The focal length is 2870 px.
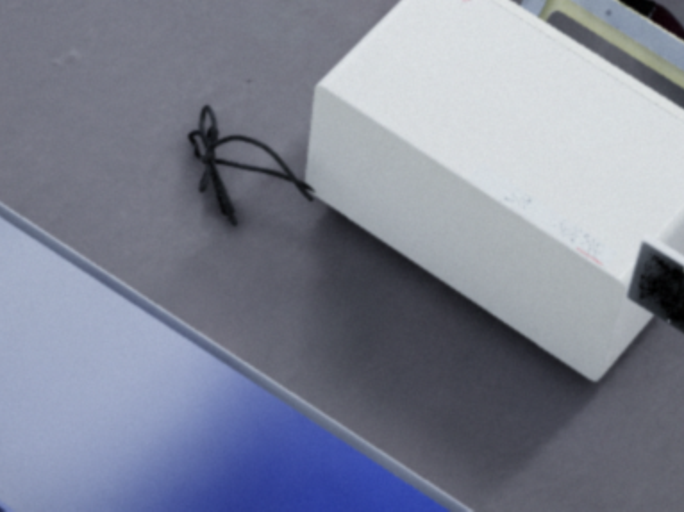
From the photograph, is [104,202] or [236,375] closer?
[104,202]

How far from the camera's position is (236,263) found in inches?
112.80

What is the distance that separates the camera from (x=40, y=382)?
143.34 inches

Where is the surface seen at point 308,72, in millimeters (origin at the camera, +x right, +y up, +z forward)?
(-36, 193, 3003)

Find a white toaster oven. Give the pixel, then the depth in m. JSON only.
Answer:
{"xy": [424, 123], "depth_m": 2.721}

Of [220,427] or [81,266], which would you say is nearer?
[81,266]

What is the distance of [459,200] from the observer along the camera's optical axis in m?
2.718

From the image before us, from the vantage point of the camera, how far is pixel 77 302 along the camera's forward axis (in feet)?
12.175

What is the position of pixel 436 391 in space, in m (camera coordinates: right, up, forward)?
(0.092, -0.133, 2.799)

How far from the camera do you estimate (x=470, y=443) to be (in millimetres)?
2770

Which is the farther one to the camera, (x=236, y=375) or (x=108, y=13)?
(x=236, y=375)

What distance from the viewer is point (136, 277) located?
2847mm

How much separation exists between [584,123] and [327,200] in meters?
0.291

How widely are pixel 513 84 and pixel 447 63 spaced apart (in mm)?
67

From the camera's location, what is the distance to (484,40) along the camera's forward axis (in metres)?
2.782

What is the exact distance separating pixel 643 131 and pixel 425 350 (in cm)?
30.9

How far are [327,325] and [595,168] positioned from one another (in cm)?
32.1

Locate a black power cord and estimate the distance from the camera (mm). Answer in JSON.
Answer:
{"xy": [209, 148], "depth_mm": 2883}

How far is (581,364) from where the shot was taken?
2.778 m
